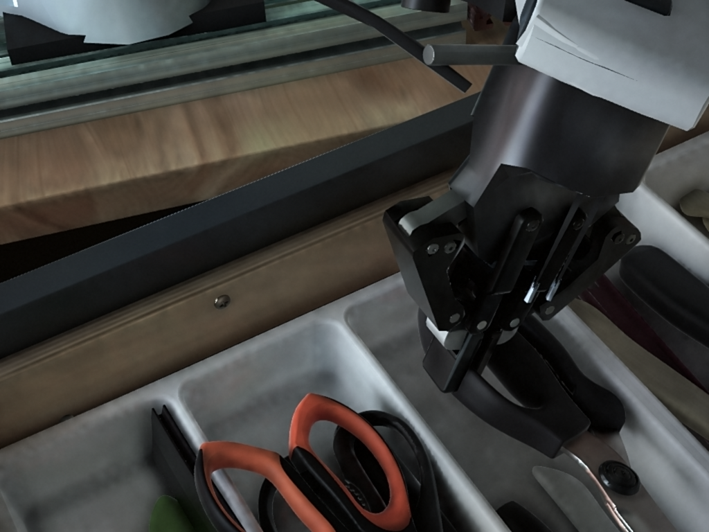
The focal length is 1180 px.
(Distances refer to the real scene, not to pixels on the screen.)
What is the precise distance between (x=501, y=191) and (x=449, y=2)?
87 mm

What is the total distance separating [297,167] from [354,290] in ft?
0.26

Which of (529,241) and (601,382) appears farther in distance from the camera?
(601,382)

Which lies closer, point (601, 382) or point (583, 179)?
point (583, 179)

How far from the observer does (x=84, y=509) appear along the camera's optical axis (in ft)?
1.88

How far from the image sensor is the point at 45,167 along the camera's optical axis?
758mm

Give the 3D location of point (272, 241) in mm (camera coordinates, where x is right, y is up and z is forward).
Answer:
(-41, 12, 583)

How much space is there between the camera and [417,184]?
0.61m

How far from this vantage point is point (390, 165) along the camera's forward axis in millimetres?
593

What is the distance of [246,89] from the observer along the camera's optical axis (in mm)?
808

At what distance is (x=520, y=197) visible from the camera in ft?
1.55

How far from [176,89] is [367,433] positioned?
337mm

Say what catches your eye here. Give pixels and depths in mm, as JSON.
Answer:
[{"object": "kitchen scissors", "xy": [429, 499], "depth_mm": 529}, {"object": "orange handled scissors", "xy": [313, 406], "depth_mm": 550}, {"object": "black scissors", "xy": [545, 384], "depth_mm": 547}, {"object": "knife", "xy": [584, 521], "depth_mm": 549}, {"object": "wooden utensil", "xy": [696, 200], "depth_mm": 694}]

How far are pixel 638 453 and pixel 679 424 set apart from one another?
1.20 inches

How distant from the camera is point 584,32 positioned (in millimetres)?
372

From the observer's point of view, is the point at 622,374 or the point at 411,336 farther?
the point at 411,336

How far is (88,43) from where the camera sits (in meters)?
0.78

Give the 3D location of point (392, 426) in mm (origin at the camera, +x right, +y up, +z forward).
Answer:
(18, -76, 556)
